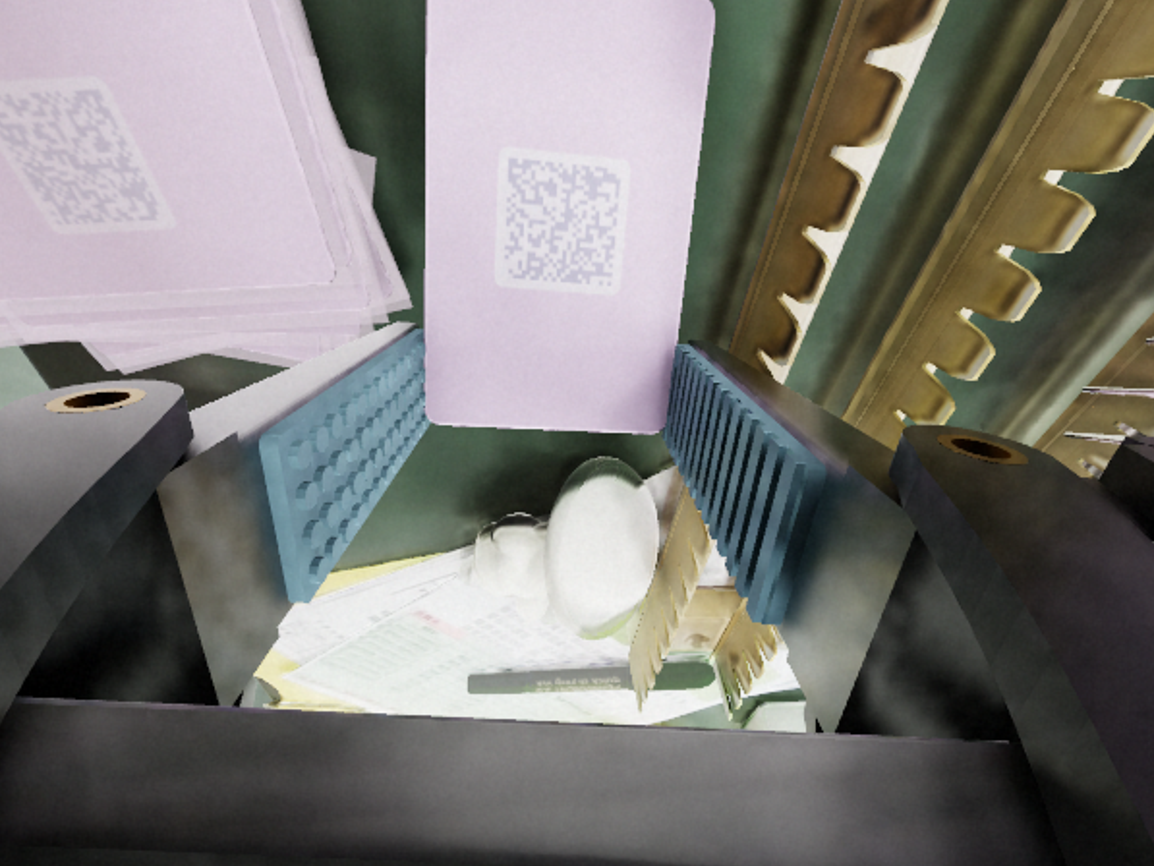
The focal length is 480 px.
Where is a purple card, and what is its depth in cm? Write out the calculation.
Position in the image: (602, 219)
Endpoints: (425, 193), (693, 205)
Apparent size = √((693 - 425)² + (205 - 193)²) = 268 px
Physical size ≈ 5.4 cm
Distance = focal length · physical size / apparent size = 480 · 5.4 / 268 = 9.7 cm
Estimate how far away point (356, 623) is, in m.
0.241
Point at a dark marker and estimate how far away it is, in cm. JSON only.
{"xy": [532, 683], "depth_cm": 26.7}
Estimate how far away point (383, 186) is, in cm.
12.0
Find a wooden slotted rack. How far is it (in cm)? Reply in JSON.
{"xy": [1149, 37], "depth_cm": 7.7}
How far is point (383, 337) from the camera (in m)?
0.090
